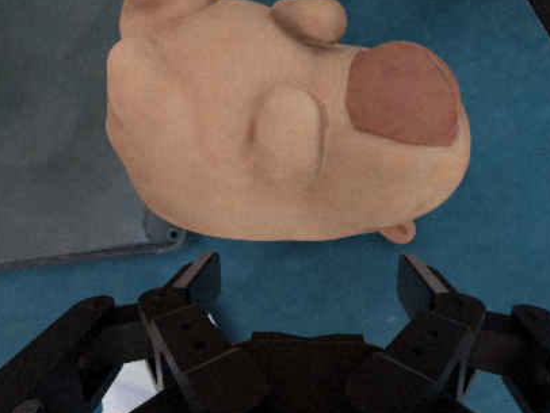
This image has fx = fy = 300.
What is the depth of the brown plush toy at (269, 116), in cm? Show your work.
True size: about 17.7 cm
Edge pixels: (107, 64), (461, 179)
Size in pixels = sqrt((461 - 107)^2 + (179 - 64)^2) = 372 px
Depth = focal length * true size / size in pixels = 300 * 17.7 / 372 = 14.3 cm
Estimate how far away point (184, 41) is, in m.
0.14
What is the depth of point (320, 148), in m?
0.13
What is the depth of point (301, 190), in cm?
14.1
